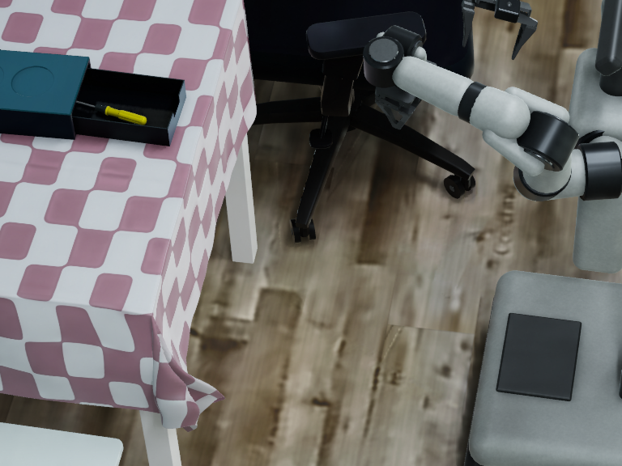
more distant of the yellow handled screwdriver at [109, 110] / the point at [581, 48]:
point at [581, 48]
camera range to the point at [151, 424] (centimeters):
372
estimated depth of the point at [521, 366] (centimeters):
400
real distance the yellow handled screwdriver at [109, 110] to the point at [588, 355] (centimeters):
109
range the point at [18, 229] to the point at [521, 366] (centimeters):
107
the point at [102, 40]–the point at [581, 48] distance (centimeters):
147
d(the point at [151, 424], the point at [619, 422]) (centimeters):
92
